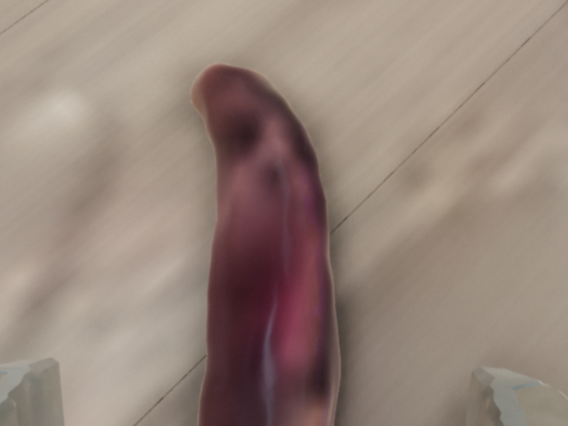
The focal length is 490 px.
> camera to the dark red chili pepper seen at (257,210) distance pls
13.6 centimetres.
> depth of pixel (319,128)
18.1 centimetres.
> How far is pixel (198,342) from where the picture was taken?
15.7 centimetres.
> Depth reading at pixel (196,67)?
19.1 centimetres.
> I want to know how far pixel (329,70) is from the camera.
18.9 centimetres.
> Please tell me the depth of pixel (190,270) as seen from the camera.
16.4 centimetres.
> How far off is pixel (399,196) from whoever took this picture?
17.2 centimetres.
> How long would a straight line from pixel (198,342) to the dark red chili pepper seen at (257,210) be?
5.1 centimetres.
